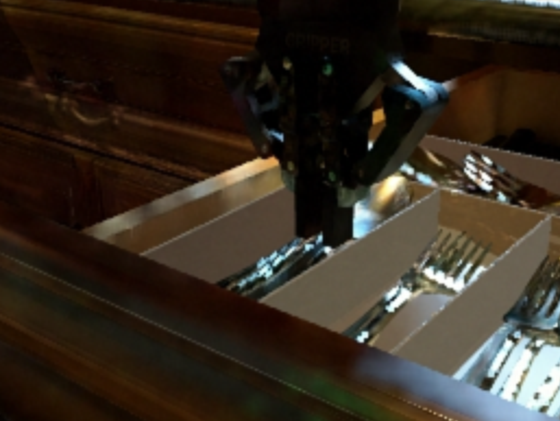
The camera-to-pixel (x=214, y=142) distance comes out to 31 in.
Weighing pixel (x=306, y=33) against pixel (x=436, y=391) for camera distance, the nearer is pixel (x=436, y=391).
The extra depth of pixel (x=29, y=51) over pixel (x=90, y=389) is 24 in.
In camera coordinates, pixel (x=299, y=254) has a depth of 19 in.
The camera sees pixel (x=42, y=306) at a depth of 12 in.
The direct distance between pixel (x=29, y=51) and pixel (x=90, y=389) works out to 27 in.
